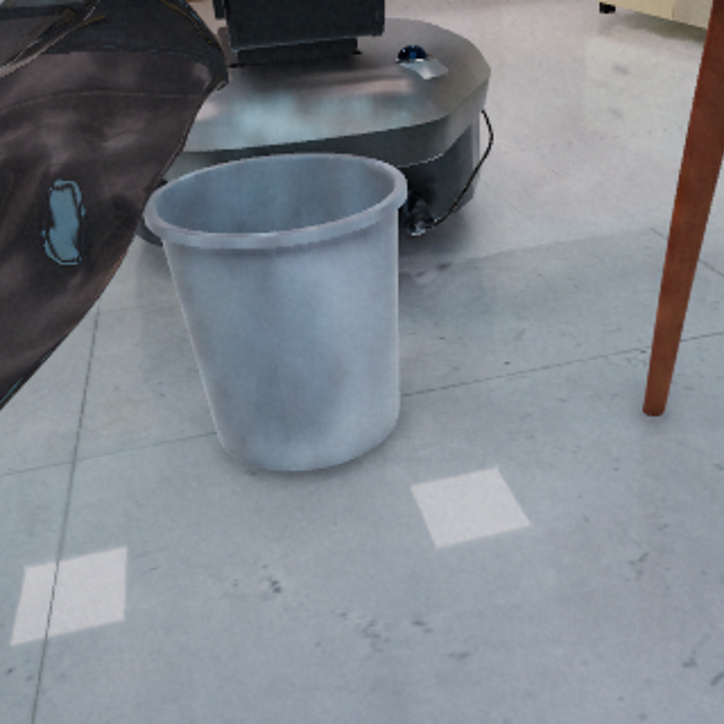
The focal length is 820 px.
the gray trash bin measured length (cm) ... 30.9
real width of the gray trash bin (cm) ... 18.7
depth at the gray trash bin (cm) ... 62.6
